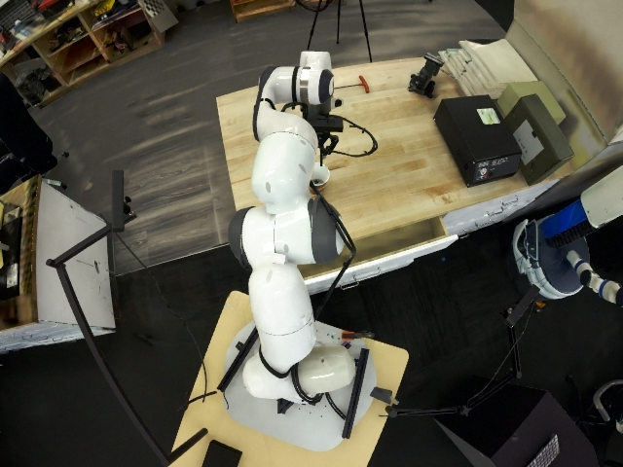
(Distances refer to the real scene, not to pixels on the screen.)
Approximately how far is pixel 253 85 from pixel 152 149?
100.0 centimetres

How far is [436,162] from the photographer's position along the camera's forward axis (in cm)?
117.0

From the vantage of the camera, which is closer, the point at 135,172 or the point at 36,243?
the point at 36,243

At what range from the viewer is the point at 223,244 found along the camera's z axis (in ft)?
6.57

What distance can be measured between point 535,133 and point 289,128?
1063 millimetres

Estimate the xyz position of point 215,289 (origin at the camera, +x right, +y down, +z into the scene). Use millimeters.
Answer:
(-614, 359, 1915)

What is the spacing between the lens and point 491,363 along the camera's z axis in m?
1.71

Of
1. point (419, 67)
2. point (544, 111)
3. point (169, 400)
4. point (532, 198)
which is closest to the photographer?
point (544, 111)

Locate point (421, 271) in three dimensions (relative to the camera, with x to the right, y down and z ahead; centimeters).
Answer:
(71.2, 24.8, 191.6)

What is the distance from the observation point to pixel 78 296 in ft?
4.74

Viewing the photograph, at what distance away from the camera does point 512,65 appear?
3.939ft

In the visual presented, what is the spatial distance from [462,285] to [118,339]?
2.39 metres

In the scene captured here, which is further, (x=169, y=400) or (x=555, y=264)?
(x=169, y=400)

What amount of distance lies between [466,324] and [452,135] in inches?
50.41

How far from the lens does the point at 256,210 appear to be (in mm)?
553

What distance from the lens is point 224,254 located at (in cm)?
198.3

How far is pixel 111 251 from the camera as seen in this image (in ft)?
6.46
